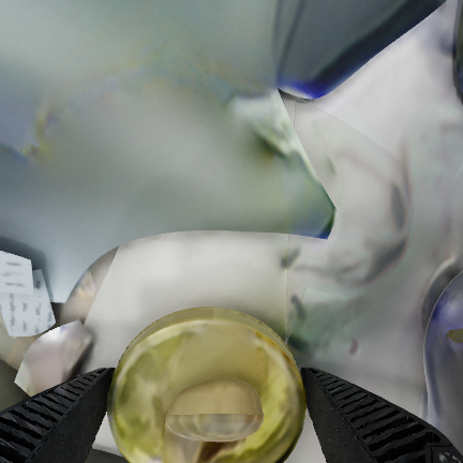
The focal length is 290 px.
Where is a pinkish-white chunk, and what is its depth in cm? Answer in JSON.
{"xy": [58, 366], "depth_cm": 13.2}
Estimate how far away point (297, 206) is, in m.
0.119
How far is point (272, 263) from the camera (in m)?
0.133
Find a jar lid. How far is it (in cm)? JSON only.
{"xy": [242, 413], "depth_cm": 9.7}
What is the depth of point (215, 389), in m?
0.104
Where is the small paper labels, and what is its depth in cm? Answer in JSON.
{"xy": [19, 316], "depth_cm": 13.9}
